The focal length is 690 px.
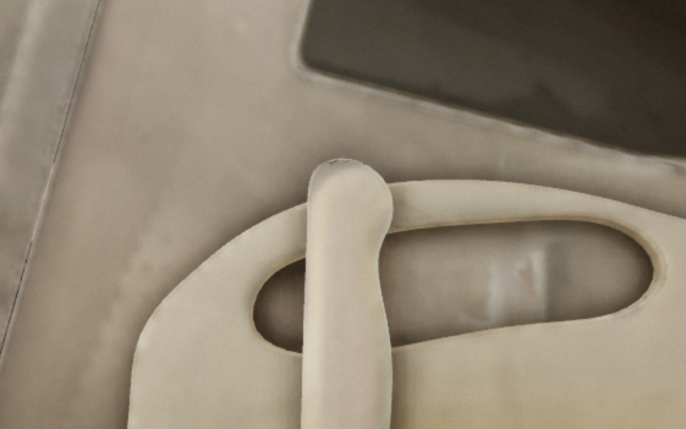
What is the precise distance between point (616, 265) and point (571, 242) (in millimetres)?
17

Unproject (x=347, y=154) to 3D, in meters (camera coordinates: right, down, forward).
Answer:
(0.002, -0.019, 0.235)

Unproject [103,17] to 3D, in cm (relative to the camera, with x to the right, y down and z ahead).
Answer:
(-7.9, -6.4, 24.8)

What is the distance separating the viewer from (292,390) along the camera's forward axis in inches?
8.31

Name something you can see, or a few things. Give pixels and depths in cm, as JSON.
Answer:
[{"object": "white handled knife", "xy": [347, 198], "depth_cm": 20.4}]

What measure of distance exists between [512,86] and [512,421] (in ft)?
0.358

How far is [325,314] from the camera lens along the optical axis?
0.647 feet

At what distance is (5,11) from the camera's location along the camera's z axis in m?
0.236

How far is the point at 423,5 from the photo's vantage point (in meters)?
0.241

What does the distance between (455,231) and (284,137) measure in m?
0.065

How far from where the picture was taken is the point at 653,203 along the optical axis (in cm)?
22.7

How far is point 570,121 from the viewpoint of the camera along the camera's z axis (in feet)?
0.756

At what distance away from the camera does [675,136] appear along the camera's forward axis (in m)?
0.228

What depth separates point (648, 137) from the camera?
0.749ft

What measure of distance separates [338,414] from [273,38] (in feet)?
0.419
